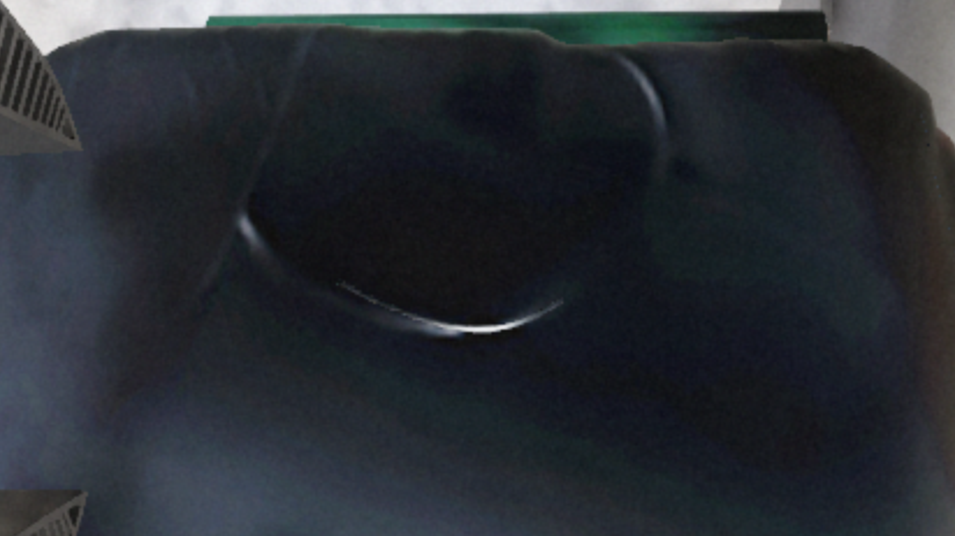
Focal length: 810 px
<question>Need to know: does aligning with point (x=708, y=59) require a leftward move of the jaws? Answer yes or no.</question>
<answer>No.</answer>
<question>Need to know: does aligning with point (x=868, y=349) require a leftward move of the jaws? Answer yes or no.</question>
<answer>No.</answer>
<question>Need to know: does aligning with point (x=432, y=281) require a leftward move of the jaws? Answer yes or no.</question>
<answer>No.</answer>
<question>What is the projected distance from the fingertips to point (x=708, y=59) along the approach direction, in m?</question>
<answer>0.039</answer>
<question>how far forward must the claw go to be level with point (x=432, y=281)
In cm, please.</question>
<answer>0.8</answer>
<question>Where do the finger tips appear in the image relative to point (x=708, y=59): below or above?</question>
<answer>Below.</answer>
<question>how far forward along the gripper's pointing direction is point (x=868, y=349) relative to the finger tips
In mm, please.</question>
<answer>9</answer>
